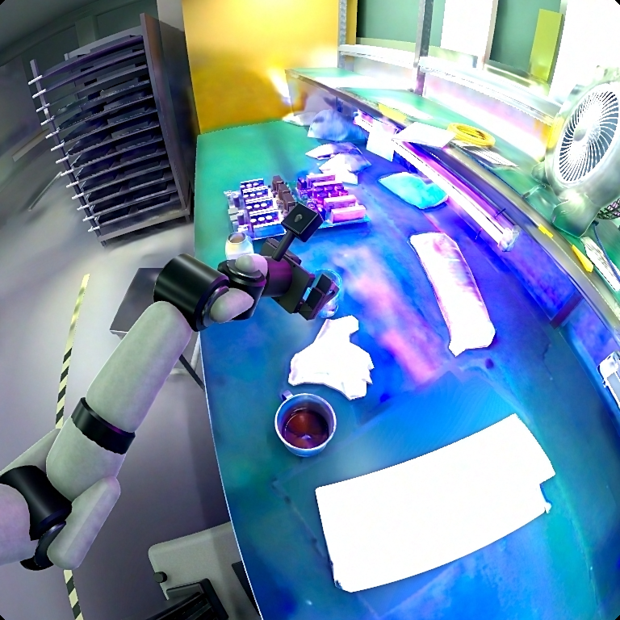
The white cloth at (332, 357) is how far from the camera (cm)?
=> 50.5 centimeters.
Give me the range from the camera to the cup at (310, 426). (Unit: cm)
=> 43.4 centimeters.
Which one is closer up, pixel (343, 618) or the long wrapped package at (455, 291)?
=> Pixel (343, 618).
Quick one: pixel (398, 509) or pixel (192, 410), which is farther out from the camera?
=> Pixel (192, 410).
How far into the scene is pixel (535, 492), counting from the camera (cm)?
=> 33.5 centimeters.
